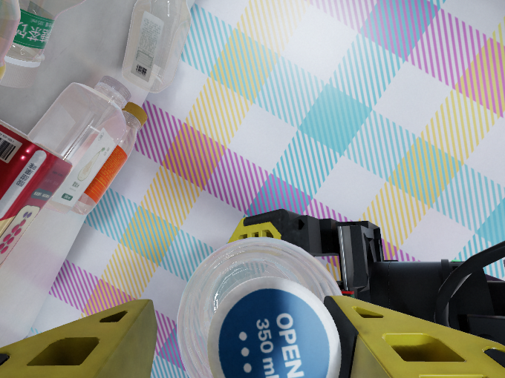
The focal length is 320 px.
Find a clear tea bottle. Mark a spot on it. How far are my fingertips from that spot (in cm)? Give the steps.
Where the fingertips would meet: pixel (235, 310), depth ~ 9.2 cm
Clear tea bottle: pixel (170, 12), depth ~ 34.8 cm
Forward = object depth - fingertip depth = 34.8 - 9.2 = 25.6 cm
Right of the fingertips ~ -6.1 cm
Down from the fingertips ~ -21.9 cm
Distance = sqrt(forward**2 + right**2 + down**2) = sqrt(25.6**2 + (-6.1)**2 + (-21.9)**2) = 34.2 cm
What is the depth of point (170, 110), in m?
0.555
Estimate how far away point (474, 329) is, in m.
0.122
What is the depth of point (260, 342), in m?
0.071
